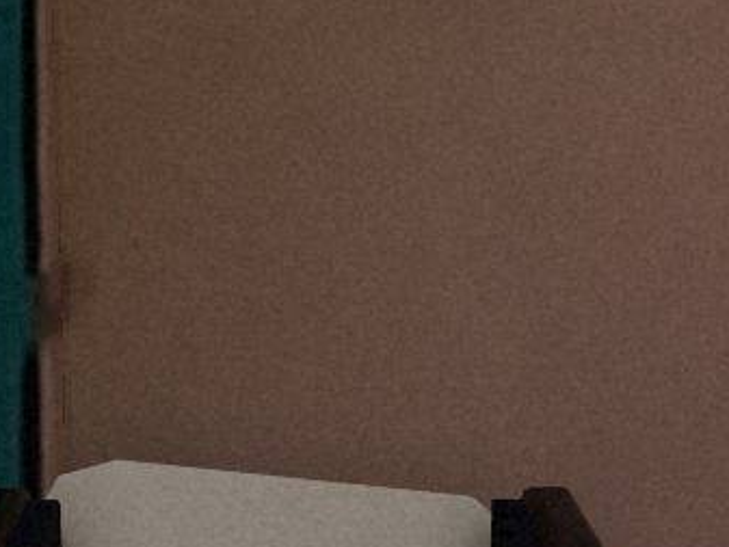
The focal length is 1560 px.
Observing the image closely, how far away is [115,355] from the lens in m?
0.21

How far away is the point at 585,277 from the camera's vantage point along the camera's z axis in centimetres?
21.7

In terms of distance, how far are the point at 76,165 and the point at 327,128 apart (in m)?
0.04

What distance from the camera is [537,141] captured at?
0.758 ft

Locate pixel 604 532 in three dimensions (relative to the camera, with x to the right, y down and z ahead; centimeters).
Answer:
(2.9, 3.2, 19.5)

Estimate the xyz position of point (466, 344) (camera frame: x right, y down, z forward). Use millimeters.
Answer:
(14, 9, 210)

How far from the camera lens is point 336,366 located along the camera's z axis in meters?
0.21

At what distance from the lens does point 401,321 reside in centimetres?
21.2

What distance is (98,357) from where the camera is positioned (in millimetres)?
209

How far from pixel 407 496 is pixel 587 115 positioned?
97 millimetres

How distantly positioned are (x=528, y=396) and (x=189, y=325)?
0.05 metres

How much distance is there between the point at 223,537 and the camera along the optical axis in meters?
0.15

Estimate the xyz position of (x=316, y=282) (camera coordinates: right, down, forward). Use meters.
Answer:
(-0.007, 0.001, 0.216)

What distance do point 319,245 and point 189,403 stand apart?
0.03 metres

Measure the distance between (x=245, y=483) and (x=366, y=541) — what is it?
13 mm

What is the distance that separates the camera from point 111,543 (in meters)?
0.15

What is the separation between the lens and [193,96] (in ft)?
0.77
